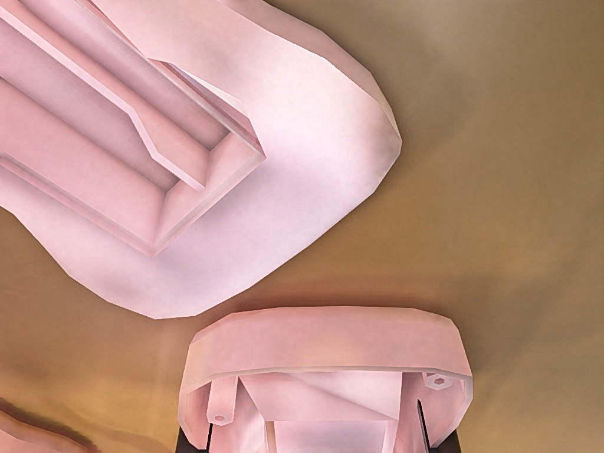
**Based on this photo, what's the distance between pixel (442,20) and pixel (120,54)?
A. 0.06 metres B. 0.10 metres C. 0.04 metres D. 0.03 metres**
C

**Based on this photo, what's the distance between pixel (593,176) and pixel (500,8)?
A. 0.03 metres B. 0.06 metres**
A

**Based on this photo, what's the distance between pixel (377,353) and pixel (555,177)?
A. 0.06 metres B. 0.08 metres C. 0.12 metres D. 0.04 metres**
D

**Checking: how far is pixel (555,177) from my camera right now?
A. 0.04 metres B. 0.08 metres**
B

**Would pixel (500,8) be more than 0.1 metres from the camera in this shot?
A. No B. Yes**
A

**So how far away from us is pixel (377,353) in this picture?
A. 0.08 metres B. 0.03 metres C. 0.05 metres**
A

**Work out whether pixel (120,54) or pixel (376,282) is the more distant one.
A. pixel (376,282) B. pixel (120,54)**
A

